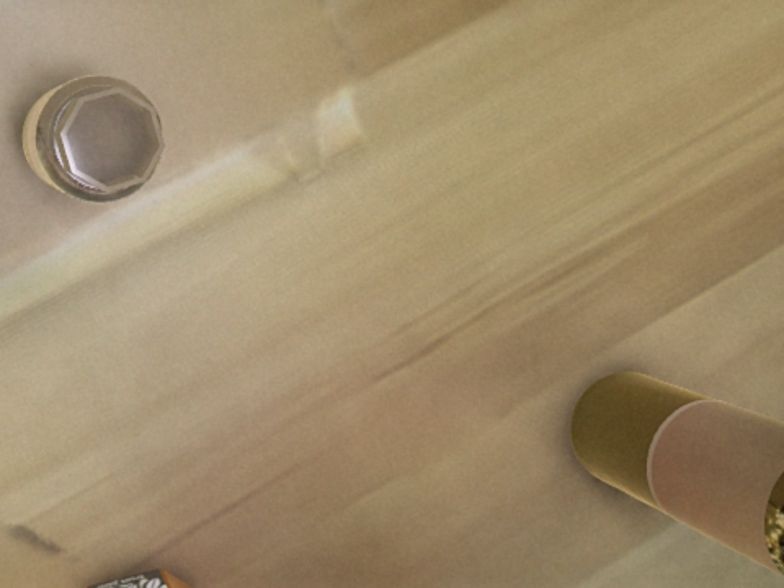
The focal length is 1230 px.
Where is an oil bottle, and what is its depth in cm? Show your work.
Pixel: (660, 425)
Opposite edges: (668, 514), (726, 403)
Size in pixels = sqrt((726 - 668)^2 + (514 - 403)^2) = 125 px
Actual size: about 4.3 cm
Depth = focal length * actual size / size in pixels = 1230 * 4.3 / 125 = 42.3 cm
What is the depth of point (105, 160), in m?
0.350
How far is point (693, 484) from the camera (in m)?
0.399
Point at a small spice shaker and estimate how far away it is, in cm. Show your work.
Pixel: (103, 162)
Opposite edges: (49, 184), (142, 91)
Size in pixels = sqrt((142 - 49)^2 + (184 - 91)^2) = 132 px
Actual size: about 4.0 cm
Depth = focal length * actual size / size in pixels = 1230 * 4.0 / 132 = 37.3 cm
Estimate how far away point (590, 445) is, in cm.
46.4
